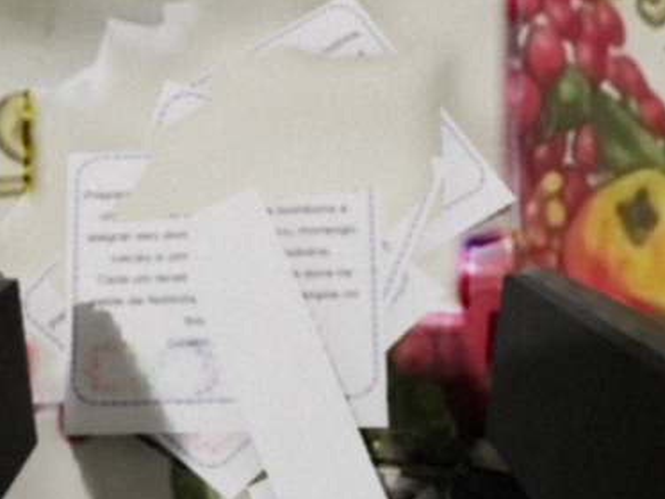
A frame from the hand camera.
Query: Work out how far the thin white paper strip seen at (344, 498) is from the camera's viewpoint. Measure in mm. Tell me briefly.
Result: Close to 109 mm.
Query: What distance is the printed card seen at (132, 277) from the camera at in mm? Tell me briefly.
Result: Estimated at 111 mm.
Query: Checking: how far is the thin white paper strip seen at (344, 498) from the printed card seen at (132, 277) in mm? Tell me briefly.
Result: Approximately 58 mm.
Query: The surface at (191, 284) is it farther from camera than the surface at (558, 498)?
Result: Yes.
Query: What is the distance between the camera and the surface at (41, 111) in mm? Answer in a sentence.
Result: It's roughly 117 mm from the lens.
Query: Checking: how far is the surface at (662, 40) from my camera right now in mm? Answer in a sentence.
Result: The surface at (662, 40) sits about 141 mm away.
